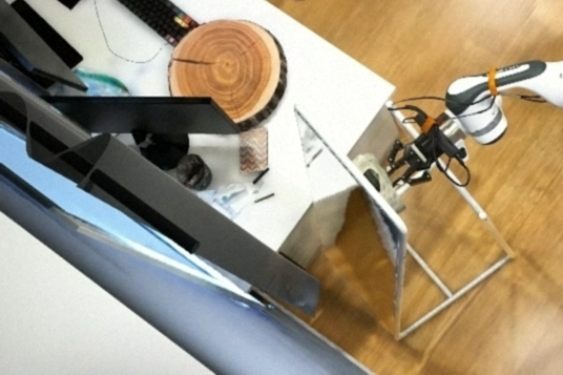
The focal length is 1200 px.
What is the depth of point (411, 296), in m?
4.158
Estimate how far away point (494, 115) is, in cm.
289.5
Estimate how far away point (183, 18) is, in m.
3.670
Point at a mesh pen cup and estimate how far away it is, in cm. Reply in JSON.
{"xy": [200, 186], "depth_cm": 350.7}
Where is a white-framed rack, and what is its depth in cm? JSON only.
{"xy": [366, 244], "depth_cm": 316.0}
